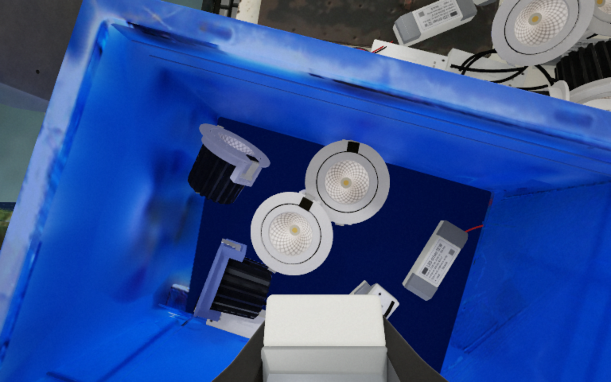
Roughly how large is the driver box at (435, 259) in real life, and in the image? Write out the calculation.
Physical size ≈ 9.1 cm
Endpoints: (415, 293), (456, 226)
Apparent size = √((456 - 415)² + (293 - 226)²) = 79 px
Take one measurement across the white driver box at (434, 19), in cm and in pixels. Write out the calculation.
Physical size ≈ 3.7 cm
Endpoints: (429, 4), (440, 33)
Apparent size = √((440 - 429)² + (33 - 4)²) = 31 px
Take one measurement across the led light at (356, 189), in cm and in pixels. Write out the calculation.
Physical size ≈ 8.7 cm
Endpoints: (321, 148), (376, 212)
Apparent size = √((376 - 321)² + (212 - 148)²) = 84 px
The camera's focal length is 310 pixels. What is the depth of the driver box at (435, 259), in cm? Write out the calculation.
Distance from the camera = focal length · physical size / apparent size = 310 · 9.1 / 79 = 35.7 cm
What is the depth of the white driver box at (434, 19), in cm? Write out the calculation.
Distance from the camera = focal length · physical size / apparent size = 310 · 3.7 / 31 = 37.0 cm
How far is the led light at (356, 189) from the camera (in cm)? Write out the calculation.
Distance from the camera = focal length · physical size / apparent size = 310 · 8.7 / 84 = 32.1 cm
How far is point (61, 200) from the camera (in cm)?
20.6
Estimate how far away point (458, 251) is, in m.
0.361
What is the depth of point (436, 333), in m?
0.380
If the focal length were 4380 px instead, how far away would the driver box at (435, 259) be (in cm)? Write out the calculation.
Distance from the camera = focal length · physical size / apparent size = 4380 · 9.1 / 79 = 504.5 cm
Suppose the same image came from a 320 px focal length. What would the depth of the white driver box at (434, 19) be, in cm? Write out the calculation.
Distance from the camera = focal length · physical size / apparent size = 320 · 3.7 / 31 = 38.2 cm
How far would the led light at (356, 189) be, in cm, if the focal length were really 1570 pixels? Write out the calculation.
Distance from the camera = focal length · physical size / apparent size = 1570 · 8.7 / 84 = 162.6 cm
